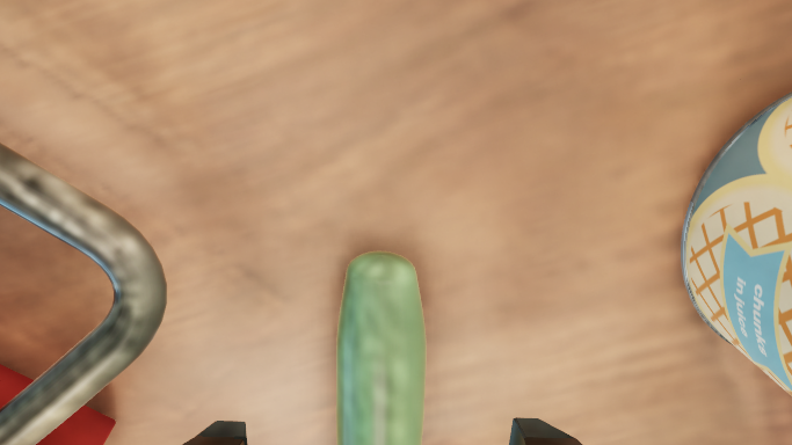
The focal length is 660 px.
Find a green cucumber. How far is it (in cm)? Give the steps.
Pixel: (370, 320)
Endpoints: (336, 399), (424, 399)
Span in pixels = 424 - 336 = 88 px
True span: about 1.9 cm
Depth = focal length * true span / span in pixels = 660 * 1.9 / 88 = 14.2 cm
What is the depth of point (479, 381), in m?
0.159
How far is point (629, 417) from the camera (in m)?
0.163
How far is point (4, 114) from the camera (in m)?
0.135
